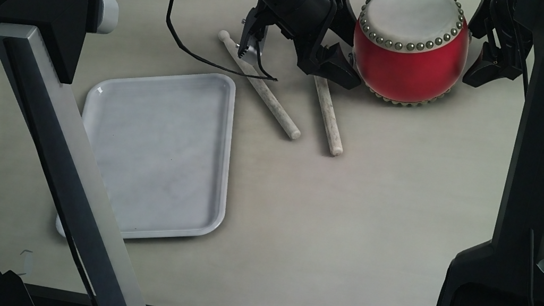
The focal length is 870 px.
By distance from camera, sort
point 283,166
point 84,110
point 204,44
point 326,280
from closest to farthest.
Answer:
point 326,280 < point 283,166 < point 84,110 < point 204,44

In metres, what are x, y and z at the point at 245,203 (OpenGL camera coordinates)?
(-0.030, -0.059, -1.001)

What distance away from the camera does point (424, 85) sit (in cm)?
103.0

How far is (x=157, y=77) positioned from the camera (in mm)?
1141

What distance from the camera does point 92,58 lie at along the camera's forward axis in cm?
120.2

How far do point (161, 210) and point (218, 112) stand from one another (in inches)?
6.46

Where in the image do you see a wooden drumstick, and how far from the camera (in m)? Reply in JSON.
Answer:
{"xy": [282, 118], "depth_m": 1.066}

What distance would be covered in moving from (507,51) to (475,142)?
118 millimetres

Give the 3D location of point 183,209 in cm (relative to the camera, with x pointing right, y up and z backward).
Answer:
(-10.2, -6.5, -100.1)

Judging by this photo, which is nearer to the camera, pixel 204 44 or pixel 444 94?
pixel 444 94

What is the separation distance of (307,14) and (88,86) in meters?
0.327

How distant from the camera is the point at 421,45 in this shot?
3.268 ft

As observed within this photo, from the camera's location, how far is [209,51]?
3.887 feet

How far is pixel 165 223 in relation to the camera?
0.990 meters

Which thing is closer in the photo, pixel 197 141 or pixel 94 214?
pixel 94 214

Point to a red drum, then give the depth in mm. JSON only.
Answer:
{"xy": [411, 34], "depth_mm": 1003}

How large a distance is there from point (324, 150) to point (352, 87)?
0.094 metres

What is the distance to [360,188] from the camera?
3.273ft

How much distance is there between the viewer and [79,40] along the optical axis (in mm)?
509
